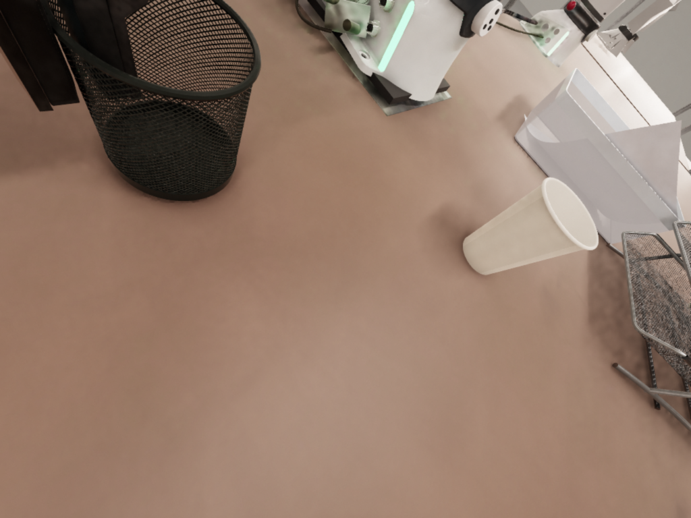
Relative to the camera, the spot at column 412, row 97 sits at a depth of 15.3 in.
A string stretched from the silver wire rack located at column 686, row 258 to the black mesh pen holder located at column 159, row 132 would measure 25.3 in.
The photo places the silver wire rack located at column 686, row 258 at a depth of 15.5 in.
Straight-line distance, the spot at column 690, row 340 to the spot at column 254, row 29: 31.1 in.
